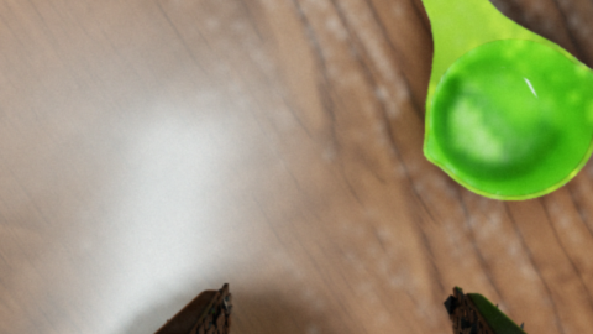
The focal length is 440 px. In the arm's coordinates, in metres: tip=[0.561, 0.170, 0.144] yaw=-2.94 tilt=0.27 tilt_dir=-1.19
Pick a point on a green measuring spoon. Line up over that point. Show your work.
Green measuring spoon: at (519, 114)
Going straight down, the gripper lands at: (348, 199)
Gap right in the image ≈ 0.055 m
Gap up in the image ≈ 0.032 m
Image right, in the arm's axes = (cos(yaw), sin(yaw)) = (cos(-2.94), sin(-2.94)) = (-0.980, -0.200)
Image up, in the arm's axes = (-sin(yaw), cos(yaw)) = (0.200, -0.980)
Move = gap right × image right + gap up × image up = 0.055 × (-0.980, -0.200) + 0.032 × (0.200, -0.980) = (-0.047, -0.042) m
Target = tip + move = (0.561, 0.170) + (-0.047, -0.042) = (0.514, 0.128) m
Length of the move = √((-0.047)² + (-0.042)²) = 0.063 m
Lined up to begin with (within 0.02 m)? 0.063 ≥ 0.02, so no
